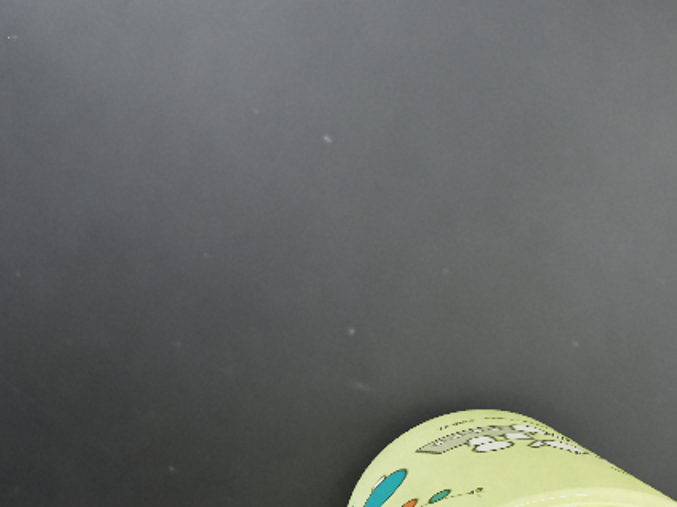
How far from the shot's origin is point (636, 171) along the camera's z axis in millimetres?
199

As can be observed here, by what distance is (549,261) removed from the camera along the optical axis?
7.80 inches

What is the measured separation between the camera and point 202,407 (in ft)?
0.651

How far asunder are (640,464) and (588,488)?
11.1 cm

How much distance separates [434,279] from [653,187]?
7.9cm

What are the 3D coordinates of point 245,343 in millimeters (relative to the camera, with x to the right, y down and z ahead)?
(-28, 27, 199)

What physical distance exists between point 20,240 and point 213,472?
3.90 inches

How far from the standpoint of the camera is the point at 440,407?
0.196 meters

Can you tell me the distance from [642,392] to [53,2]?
9.46 inches

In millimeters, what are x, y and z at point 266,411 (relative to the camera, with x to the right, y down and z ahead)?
(-22, 48, 198)

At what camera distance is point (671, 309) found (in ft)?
0.642

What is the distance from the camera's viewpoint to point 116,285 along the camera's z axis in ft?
0.664

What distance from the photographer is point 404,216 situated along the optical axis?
201 mm

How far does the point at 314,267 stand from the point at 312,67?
0.208ft

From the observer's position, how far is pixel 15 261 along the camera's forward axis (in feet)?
0.670

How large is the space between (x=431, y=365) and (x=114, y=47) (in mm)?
147

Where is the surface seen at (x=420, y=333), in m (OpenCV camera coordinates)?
(0.025, 0.024, 0.198)

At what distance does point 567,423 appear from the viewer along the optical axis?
194mm
